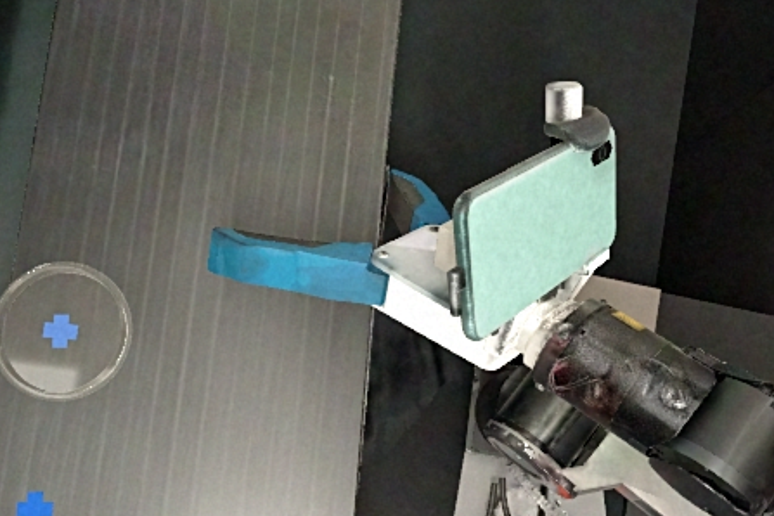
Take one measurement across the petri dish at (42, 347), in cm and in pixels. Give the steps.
Real size ≈ 9.4 cm
Edges: (60, 261), (60, 401)
Size in pixels = 401 - 261 = 140 px
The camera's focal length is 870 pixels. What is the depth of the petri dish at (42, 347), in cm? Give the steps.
Distance from the camera = focal length * real size / size in pixels = 870 * 9.4 / 140 = 58.4 cm
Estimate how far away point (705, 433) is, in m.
0.419
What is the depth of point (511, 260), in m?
0.424
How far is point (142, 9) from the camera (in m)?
0.631
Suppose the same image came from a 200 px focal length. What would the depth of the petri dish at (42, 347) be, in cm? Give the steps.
Distance from the camera = focal length * real size / size in pixels = 200 * 9.4 / 140 = 13.4 cm
